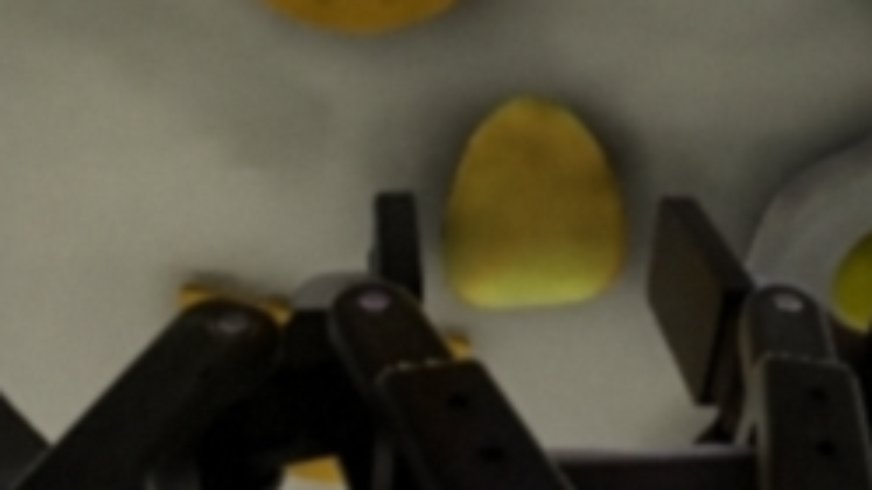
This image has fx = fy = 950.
**Measure the width of the toy food at pixel (541,187) from the image. (Unit: cm) Roughly is fine. Just the number.**
3

**Give me the depth of the toy food at pixel (541,187). (Unit: cm) Roughly is fine. Just the number.**
17

